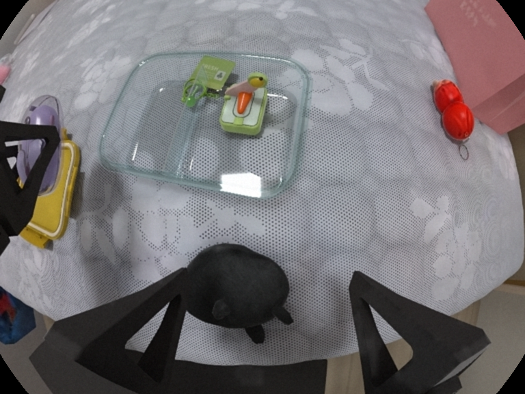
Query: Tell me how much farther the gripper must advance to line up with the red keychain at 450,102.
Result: About 6.0in.
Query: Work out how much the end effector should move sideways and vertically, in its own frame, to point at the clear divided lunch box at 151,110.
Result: Left: 5.6in, then up: 3.8in.
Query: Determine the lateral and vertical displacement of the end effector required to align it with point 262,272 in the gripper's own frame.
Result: Left: 0.2in, then down: 1.1in.
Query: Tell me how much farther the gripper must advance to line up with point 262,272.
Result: About 1.4in.
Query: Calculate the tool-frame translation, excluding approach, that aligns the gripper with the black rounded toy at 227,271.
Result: Left: 1.2in, then down: 1.0in.
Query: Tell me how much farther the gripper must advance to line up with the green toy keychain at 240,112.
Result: About 4.6in.
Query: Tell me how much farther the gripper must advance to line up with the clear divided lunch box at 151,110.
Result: About 5.8in.
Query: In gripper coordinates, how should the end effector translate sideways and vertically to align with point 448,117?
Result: Right: 9.5in, then up: 4.2in.
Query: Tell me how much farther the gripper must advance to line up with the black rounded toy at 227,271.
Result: About 1.3in.
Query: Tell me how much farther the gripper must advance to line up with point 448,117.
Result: About 5.8in.
